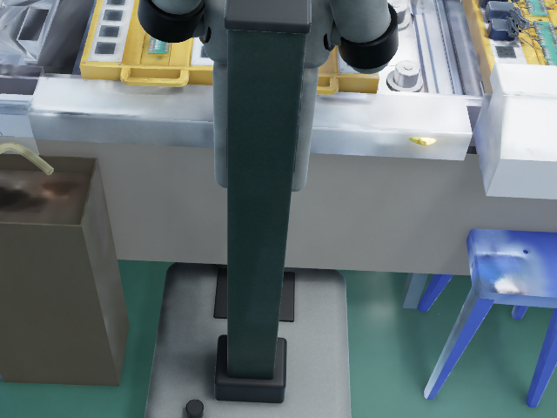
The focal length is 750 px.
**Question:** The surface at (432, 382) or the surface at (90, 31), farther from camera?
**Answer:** surface at (432, 382)

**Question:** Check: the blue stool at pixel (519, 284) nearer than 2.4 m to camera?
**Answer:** Yep.

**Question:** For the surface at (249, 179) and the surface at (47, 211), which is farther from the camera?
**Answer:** surface at (47, 211)

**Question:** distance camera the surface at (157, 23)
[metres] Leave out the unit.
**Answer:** 1.09

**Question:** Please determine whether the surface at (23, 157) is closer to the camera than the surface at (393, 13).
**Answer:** Nope.

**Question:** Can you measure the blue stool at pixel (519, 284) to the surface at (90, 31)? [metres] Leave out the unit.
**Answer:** 1.07

